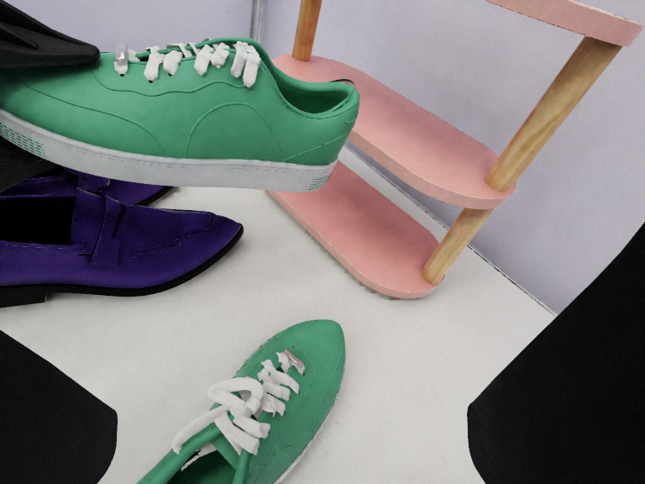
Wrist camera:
Along the gripper's forward direction, how far do the fingertips have left to the purple shoe near column 102, row 224? Answer: 10.1 inches
What lateral and vertical jog brings the TCP onto the line toward the green shoe near column 226, row 139? Answer: left 2.7 inches / up 5.0 inches
Sideways move to line up with the purple shoe near column 102, row 224, please. Answer: left 8.7 inches
Does the pink shoe shelf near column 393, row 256 lie left or right of the jaws? Answer: right
how far from the surface at column 277, row 127 are the gripper tips right now Answer: 9.3 inches
Does reaching the surface at column 51, row 117 mean moving the hand left or right? Answer: left
With respect to the gripper, is the surface at column 180, row 444 located on the left or on the right? Answer: left
distance camera the pink shoe shelf Answer: 19.7 inches
